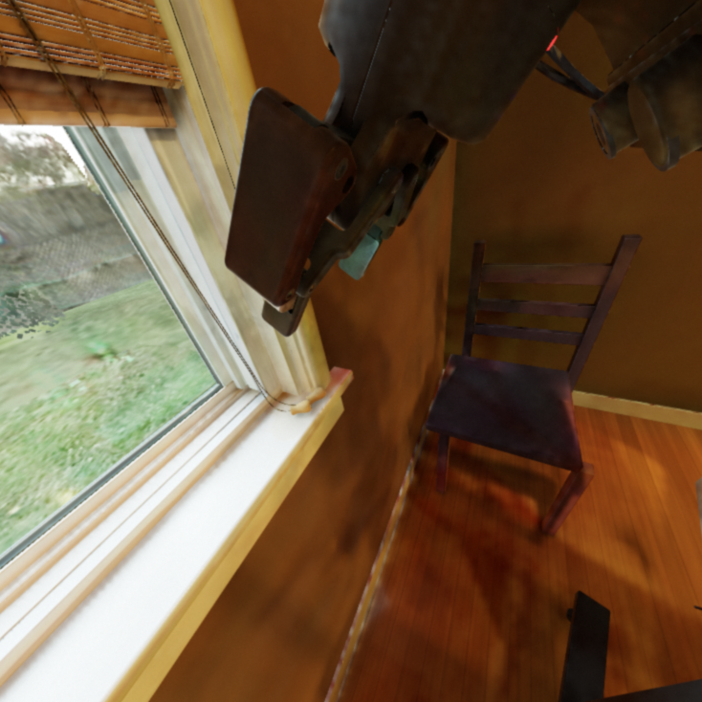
The camera is separated from the chair near x=463, y=399 by 103 cm.
Along the camera's viewing axis, the blind cord near x=312, y=399 is 41 cm out.
Of the spot at x=453, y=559 and the spot at x=398, y=120, the camera is closer to the spot at x=398, y=120.
Looking at the spot at x=481, y=496 and the spot at x=46, y=49, what sits nearer the lens is the spot at x=46, y=49.
By my estimate, the spot at x=113, y=137 is 25 cm from the camera.
The spot at x=675, y=162 sits 6 cm from the camera.
